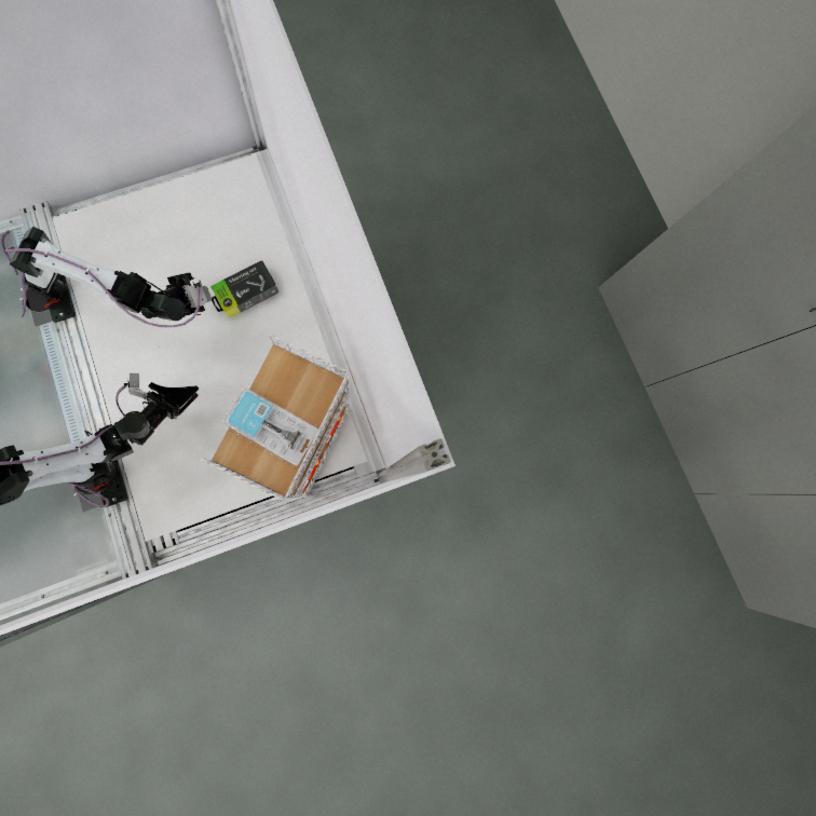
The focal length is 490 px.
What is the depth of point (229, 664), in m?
2.098
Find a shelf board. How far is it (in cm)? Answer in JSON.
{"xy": [280, 374], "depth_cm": 109.5}
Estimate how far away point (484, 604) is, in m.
2.149
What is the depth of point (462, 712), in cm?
207.9
